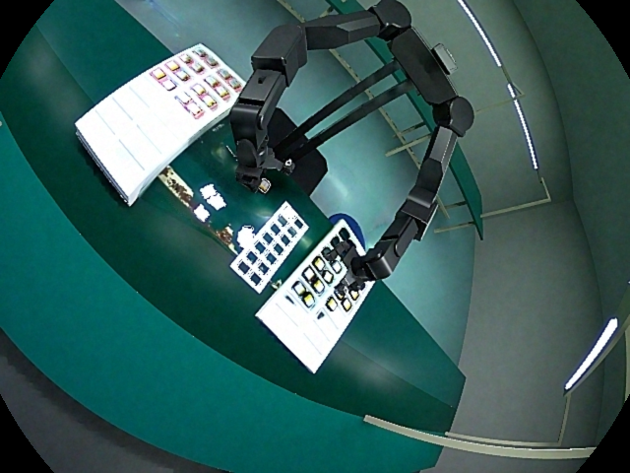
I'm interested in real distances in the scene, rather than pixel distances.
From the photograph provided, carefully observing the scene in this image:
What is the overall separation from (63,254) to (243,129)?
0.52 metres

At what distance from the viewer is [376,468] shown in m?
0.83

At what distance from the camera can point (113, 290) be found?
0.42 metres

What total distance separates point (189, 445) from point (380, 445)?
948mm

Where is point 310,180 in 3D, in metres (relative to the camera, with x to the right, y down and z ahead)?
(-0.028, -0.357, 1.529)

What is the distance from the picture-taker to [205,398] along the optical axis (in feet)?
1.63

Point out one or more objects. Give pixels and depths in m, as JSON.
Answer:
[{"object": "white tray", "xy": [319, 332], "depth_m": 0.766}, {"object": "white sheet", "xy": [289, 214], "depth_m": 0.778}]

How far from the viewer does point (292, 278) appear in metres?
0.72

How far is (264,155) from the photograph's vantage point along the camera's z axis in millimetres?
544

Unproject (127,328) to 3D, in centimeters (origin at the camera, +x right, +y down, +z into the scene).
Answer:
(-43.9, 21.5, 42.0)

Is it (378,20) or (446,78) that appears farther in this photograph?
(446,78)

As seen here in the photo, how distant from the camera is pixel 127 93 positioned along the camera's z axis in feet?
1.39

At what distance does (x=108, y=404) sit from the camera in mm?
329

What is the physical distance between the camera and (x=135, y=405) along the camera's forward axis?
374mm

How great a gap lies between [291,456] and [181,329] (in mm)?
598

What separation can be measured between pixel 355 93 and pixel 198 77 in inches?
24.39

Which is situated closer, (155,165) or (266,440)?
(155,165)

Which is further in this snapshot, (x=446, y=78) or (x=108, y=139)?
(x=446, y=78)
